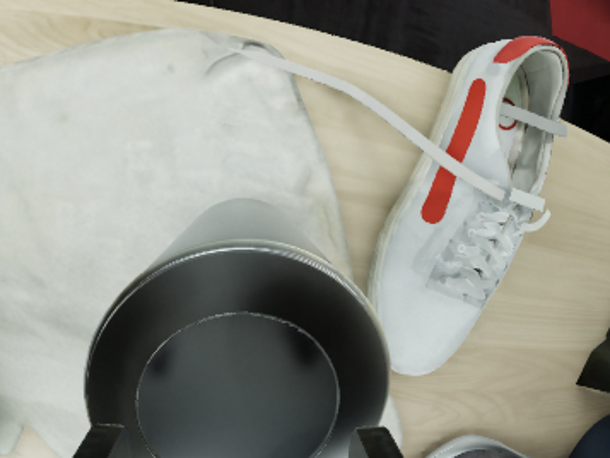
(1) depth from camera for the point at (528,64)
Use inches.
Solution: 9.5 inches
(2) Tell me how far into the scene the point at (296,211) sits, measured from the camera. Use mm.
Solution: 255 millimetres
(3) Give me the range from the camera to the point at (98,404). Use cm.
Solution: 9.2 centimetres
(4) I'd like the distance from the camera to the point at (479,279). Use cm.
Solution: 23.3 centimetres
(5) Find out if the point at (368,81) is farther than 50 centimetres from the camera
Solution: no
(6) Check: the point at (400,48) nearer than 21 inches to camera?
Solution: no
